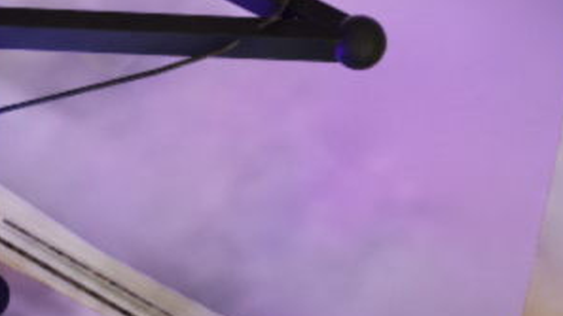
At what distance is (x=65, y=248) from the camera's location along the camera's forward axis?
297.3cm

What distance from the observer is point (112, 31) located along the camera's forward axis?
181.8 centimetres

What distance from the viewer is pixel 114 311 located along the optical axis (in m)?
2.919

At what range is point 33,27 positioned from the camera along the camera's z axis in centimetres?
181.6

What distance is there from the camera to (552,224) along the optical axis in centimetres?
215.7

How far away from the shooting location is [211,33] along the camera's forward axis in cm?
182.1
